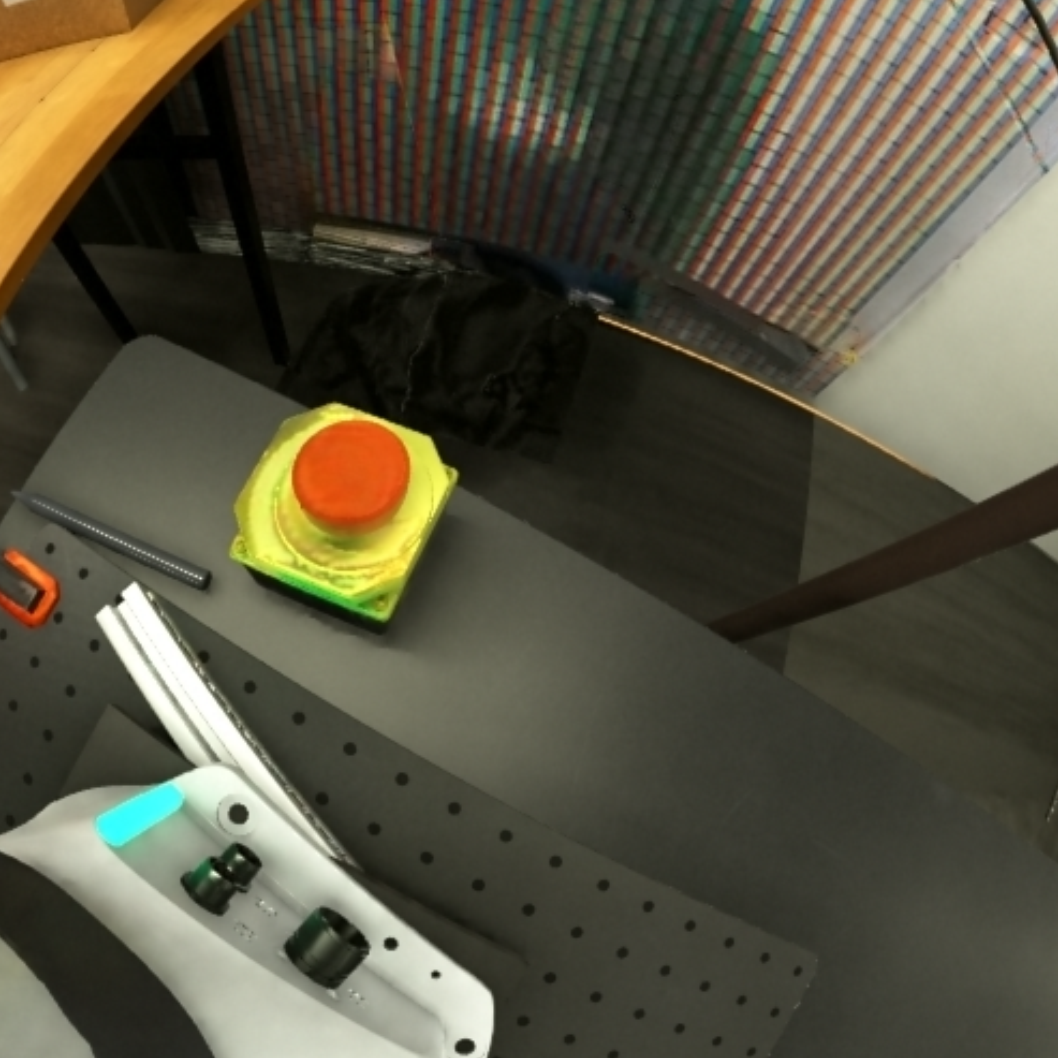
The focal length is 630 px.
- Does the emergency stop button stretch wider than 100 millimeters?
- no
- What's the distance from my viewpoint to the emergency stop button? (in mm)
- roughly 203 millimeters
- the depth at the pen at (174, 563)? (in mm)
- roughly 281 millimeters
